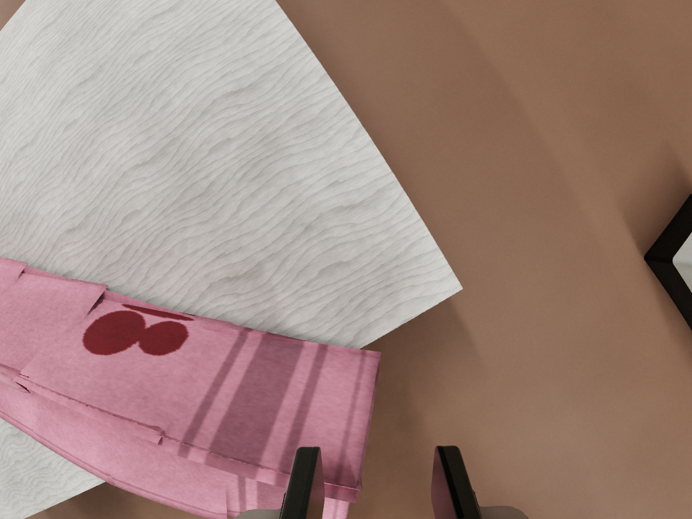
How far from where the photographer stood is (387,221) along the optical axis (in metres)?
0.177

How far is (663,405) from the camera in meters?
0.225

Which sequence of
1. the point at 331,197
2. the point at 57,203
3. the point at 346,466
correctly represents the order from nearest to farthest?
the point at 346,466 → the point at 331,197 → the point at 57,203

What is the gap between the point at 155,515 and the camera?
11.53 inches

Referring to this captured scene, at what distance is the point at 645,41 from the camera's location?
0.700 ft

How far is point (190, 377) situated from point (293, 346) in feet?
0.159

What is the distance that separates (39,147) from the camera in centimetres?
20.6

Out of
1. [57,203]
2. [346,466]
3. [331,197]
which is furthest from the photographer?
[57,203]

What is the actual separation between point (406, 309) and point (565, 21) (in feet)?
0.781

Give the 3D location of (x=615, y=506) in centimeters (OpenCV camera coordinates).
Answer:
(22.0, 20.2, 23.3)

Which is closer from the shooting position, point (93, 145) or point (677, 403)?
point (93, 145)

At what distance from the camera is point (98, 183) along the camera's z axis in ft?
0.651

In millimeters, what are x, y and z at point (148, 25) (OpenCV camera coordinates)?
(-117, -138, 190)

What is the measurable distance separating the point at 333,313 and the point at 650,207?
0.751 ft

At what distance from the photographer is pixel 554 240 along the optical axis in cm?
23.5

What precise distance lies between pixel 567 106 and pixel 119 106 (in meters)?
0.280

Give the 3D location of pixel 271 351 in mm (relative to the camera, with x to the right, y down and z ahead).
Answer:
(-33, 41, 174)

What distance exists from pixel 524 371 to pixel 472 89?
0.623 feet

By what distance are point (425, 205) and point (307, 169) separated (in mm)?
94

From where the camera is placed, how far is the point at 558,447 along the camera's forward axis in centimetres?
24.0

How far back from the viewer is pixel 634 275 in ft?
0.743

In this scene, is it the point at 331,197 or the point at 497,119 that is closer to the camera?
the point at 331,197
